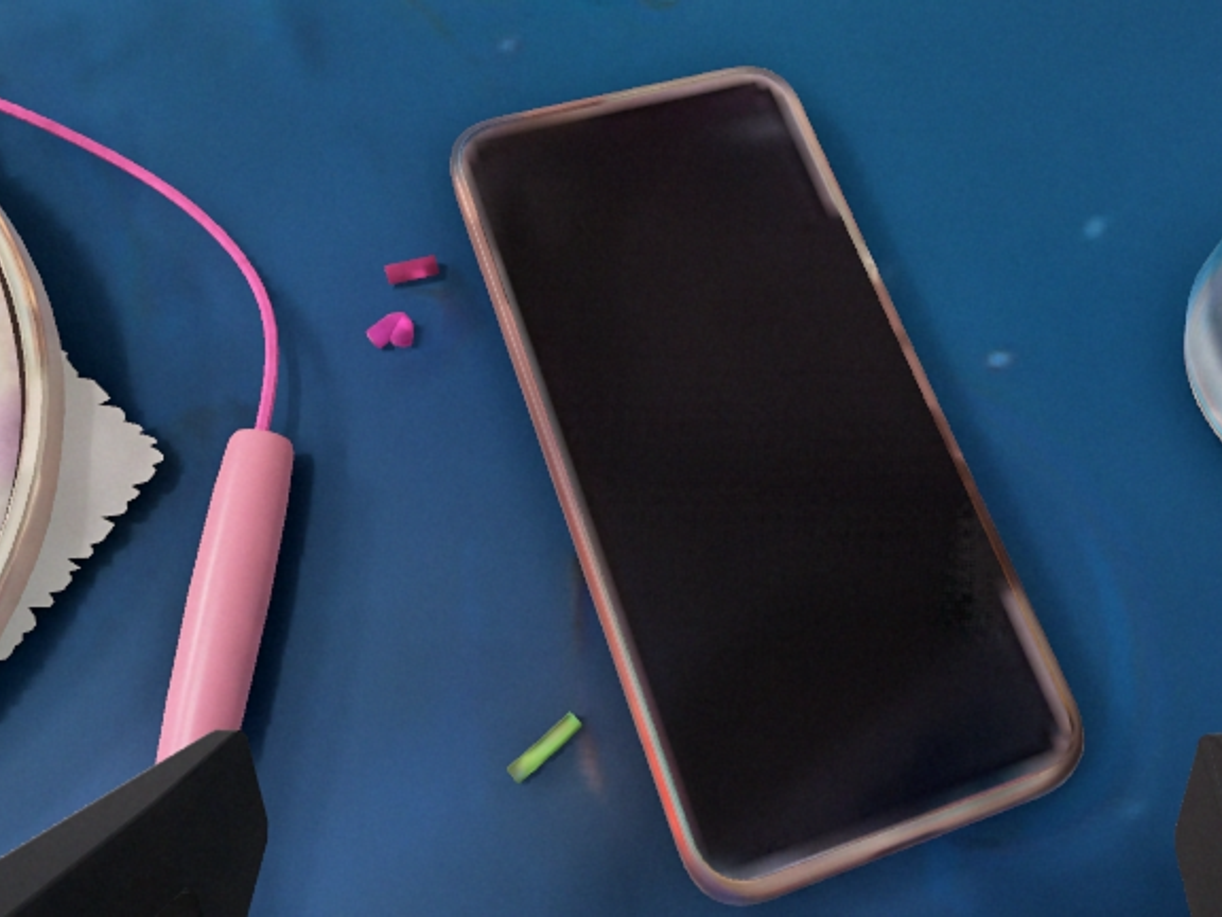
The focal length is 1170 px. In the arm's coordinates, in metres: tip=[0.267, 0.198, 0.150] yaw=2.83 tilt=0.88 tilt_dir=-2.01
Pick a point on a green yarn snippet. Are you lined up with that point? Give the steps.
Green yarn snippet: pixel (539, 754)
Spot straight below the gripper: (630, 839)
Gap right in the picture ≈ -0.017 m
Gap up in the picture ≈ 0.013 m
Picture right, in the arm's axes = (cos(yaw), sin(yaw)) = (cos(2.83), sin(2.83)) = (-0.952, 0.307)
Picture up, in the arm's axes = (-sin(yaw), cos(yaw)) = (-0.307, -0.952)
Move = gap right * picture right + gap up * picture up = -0.017 * (-0.952, 0.307) + 0.013 * (-0.307, -0.952) = (0.012, -0.018) m
New position = tip + move = (0.267, 0.198) + (0.012, -0.018) = (0.279, 0.180) m
Distance to move = sqrt(0.012^2 + (-0.018)^2) = 0.022 m
Lined up (within 0.02 m)? 0.022 >= 0.02, so no
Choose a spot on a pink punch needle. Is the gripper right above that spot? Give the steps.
Pink punch needle: pixel (240, 535)
Spot straight below the gripper: (630, 839)
Gap right in the picture ≈ -0.071 m
Gap up in the picture ≈ 0.048 m
Picture right, in the arm's axes = (cos(yaw), sin(yaw)) = (cos(2.83), sin(2.83)) = (-0.952, 0.307)
Picture up, in the arm's axes = (-sin(yaw), cos(yaw)) = (-0.307, -0.952)
Move = gap right * picture right + gap up * picture up = -0.071 * (-0.952, 0.307) + 0.048 * (-0.307, -0.952) = (0.053, -0.067) m
New position = tip + move = (0.267, 0.198) + (0.053, -0.067) = (0.320, 0.131) m
Distance to move = sqrt(0.053^2 + (-0.067)^2) = 0.085 m
Lined up (within 0.02 m)? 0.085 >= 0.02, so no
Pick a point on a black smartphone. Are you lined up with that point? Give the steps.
Black smartphone: pixel (720, 412)
Spot straight below the gripper: (630, 839)
Gap right in the picture ≈ 0.014 m
Gap up in the picture ≈ 0.079 m
Picture right, in the arm's axes = (cos(yaw), sin(yaw)) = (cos(2.83), sin(2.83)) = (-0.952, 0.307)
Picture up, in the arm's axes = (-sin(yaw), cos(yaw)) = (-0.307, -0.952)
Move = gap right * picture right + gap up * picture up = 0.014 * (-0.952, 0.307) + 0.079 * (-0.307, -0.952) = (-0.038, -0.071) m
New position = tip + move = (0.267, 0.198) + (-0.038, -0.071) = (0.229, 0.127) m
Distance to move = sqrt((-0.038)^2 + (-0.071)^2) = 0.081 m
Lined up (within 0.02 m)? 0.081 >= 0.02, so no
